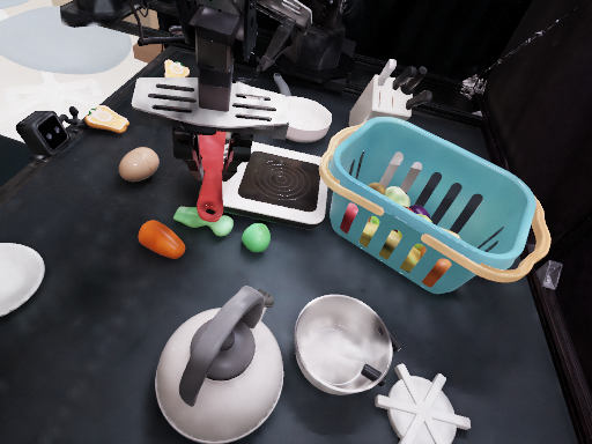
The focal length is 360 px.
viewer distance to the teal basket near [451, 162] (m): 0.499
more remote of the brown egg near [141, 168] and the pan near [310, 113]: pan
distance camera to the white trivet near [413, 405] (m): 0.366
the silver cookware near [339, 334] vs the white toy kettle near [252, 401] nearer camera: white toy kettle
